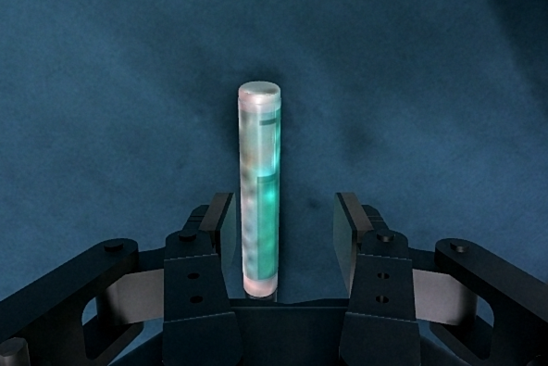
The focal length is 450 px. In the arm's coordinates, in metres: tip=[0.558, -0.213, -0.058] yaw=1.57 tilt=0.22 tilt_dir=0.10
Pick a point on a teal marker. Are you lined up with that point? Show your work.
Teal marker: pixel (266, 242)
Going straight down, the gripper lands at: (281, 167)
Gap right in the image ≈ -0.008 m
Gap up in the image ≈ -0.028 m
Image right, in the arm's axes = (cos(yaw), sin(yaw)) = (cos(1.57), sin(1.57)) = (0.001, 1.000)
Image up, in the arm's axes = (-sin(yaw), cos(yaw)) = (-1.000, 0.001)
Move = gap right × image right + gap up × image up = -0.008 × (0.001, 1.000) + (-0.028) × (-1.000, 0.001) = (0.028, -0.008) m
Goal = tip + move = (0.558, -0.213) + (0.028, -0.008) = (0.586, -0.221) m
Length of the move = √(0.028² + (-0.008)²) = 0.029 m
Lined up (within 0.02 m)? 0.029 ≥ 0.02, so no
